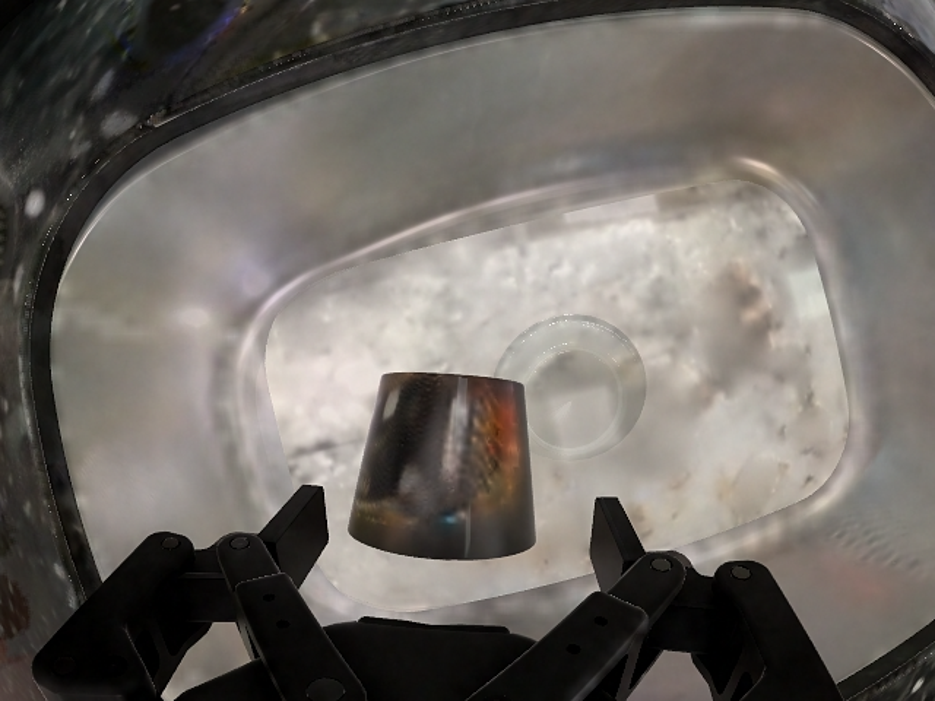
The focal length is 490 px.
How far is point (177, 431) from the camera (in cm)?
24.8
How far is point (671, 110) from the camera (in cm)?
22.9
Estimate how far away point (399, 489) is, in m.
0.201
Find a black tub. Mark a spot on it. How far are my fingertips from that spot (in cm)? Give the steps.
Where the fingertips would meet: at (460, 503), depth ≈ 15.9 cm
Black tub: at (424, 488), depth ≈ 19.8 cm
Forward = object depth − fingertip depth = 19.8 − 15.9 = 3.9 cm
Right of the fingertips ≈ -1.6 cm
Down from the fingertips ≈ 0.6 cm
Total distance = √(forward² + right² + down²) = √(3.9² + (-1.6)² + 0.6²) = 4.3 cm
